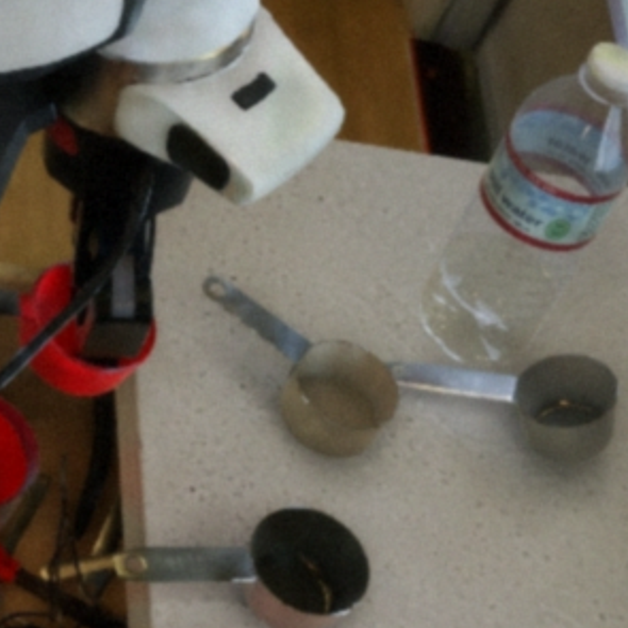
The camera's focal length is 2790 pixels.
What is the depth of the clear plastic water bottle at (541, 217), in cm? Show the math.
Physical span ≈ 6.4 cm
Opposite edges: (479, 183), (591, 244)
Apparent span = √((591 - 479)² + (244 - 183)²) = 128 px
Depth = focal length × physical span / apparent span = 2790 × 6.4 / 128 = 139.5 cm
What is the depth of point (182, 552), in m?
1.313
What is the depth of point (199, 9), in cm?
109.7
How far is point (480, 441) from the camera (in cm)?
144.6
